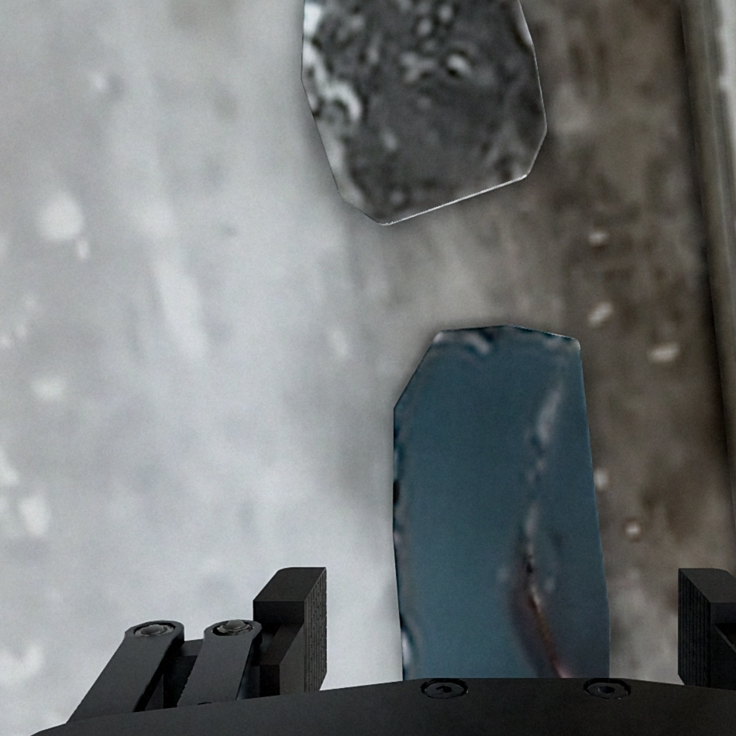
Check whether the blue scraper blade sits less than 1 inch away from the jaw tips. Reply YES or NO.
NO
which one closer to gripper, the spot at column 582, row 177 or the dark grey mottled slab at column 435, row 14?
the spot at column 582, row 177
What distance lies between the spot at column 204, row 253 and the tips of the gripper?
4.0 inches
how far forward along the tool axis is the spot at column 650, row 37 relative to the finger tips
1.3 inches
what's the in-plane offset to the spot at column 650, row 37 from the tool tip's line
right by 1.2 inches and up by 4.3 inches
